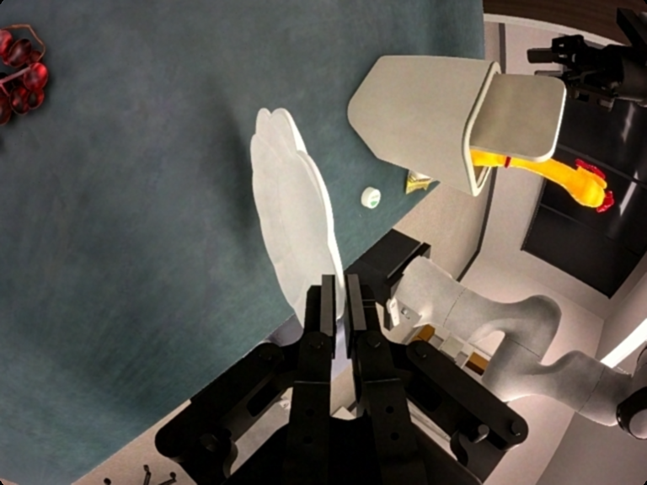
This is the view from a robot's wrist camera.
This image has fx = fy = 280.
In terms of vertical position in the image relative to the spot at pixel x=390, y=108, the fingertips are further down.
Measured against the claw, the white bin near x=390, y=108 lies right.
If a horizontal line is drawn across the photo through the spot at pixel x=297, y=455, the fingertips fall above it.
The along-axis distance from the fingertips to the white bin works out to 8 inches.
